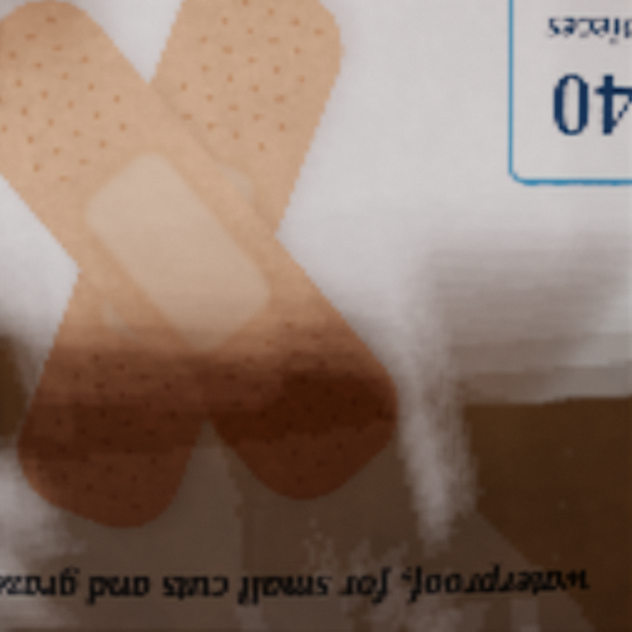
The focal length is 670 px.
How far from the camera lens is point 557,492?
6.1 cm

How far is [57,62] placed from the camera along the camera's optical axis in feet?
0.191

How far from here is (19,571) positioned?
60mm

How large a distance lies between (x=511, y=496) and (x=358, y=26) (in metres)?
0.043

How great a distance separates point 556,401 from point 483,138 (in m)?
0.024

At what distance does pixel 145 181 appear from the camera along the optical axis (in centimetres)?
5.8

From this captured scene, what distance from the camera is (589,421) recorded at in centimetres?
6.0

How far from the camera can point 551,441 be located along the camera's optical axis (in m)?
0.060

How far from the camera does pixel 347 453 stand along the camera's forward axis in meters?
0.060

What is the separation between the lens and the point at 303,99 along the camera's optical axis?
5.8 centimetres

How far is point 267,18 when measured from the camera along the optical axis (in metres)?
0.058

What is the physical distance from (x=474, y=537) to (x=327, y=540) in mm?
13

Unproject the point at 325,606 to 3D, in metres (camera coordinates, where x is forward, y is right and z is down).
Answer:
(0.060, 0.001, 0.026)

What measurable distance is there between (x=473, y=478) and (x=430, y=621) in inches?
0.53

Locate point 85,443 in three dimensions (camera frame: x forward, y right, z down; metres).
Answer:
(0.060, -0.020, 0.011)

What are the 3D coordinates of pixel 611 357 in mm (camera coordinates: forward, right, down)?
(60, 26, 4)
